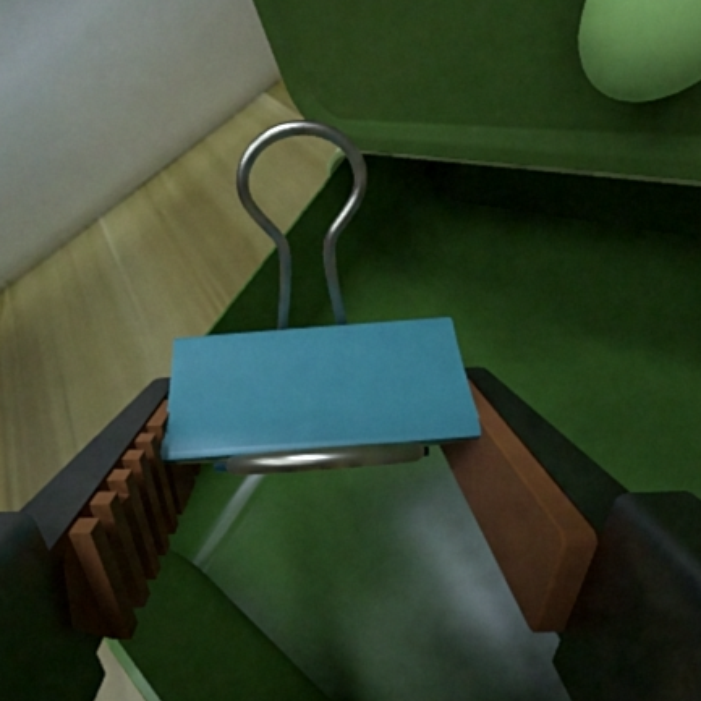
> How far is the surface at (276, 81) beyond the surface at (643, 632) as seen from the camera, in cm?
The depth of the surface at (276, 81) exceeds that of the surface at (643, 632) by 33.8 cm.
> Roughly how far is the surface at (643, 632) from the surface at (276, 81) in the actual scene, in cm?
The estimated distance from the surface at (276, 81) to the surface at (643, 632) is 42.1 cm.
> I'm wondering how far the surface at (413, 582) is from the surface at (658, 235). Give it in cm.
The distance of the surface at (658, 235) from the surface at (413, 582) is about 15.6 cm.
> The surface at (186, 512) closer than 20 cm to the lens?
Yes
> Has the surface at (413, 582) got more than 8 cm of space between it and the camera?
Yes
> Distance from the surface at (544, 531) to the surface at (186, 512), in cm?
A string stretched from the surface at (186, 512) to the surface at (544, 531) would measure 14.4 cm.
